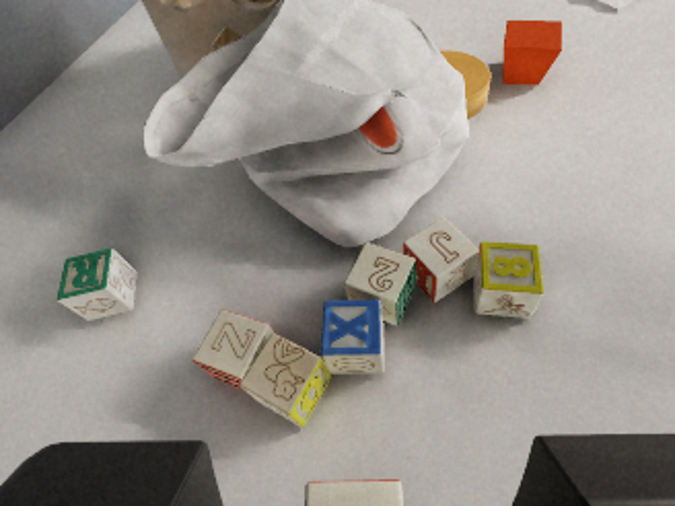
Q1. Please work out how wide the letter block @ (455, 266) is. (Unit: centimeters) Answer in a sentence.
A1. Width-wise, the letter block @ (455, 266) comes in at 3.5 centimeters.

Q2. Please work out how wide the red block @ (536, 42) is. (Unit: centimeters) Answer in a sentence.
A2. Width-wise, the red block @ (536, 42) comes in at 4.0 centimeters.

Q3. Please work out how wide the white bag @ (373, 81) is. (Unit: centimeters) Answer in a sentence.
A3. Width-wise, the white bag @ (373, 81) comes in at 16.3 centimeters.

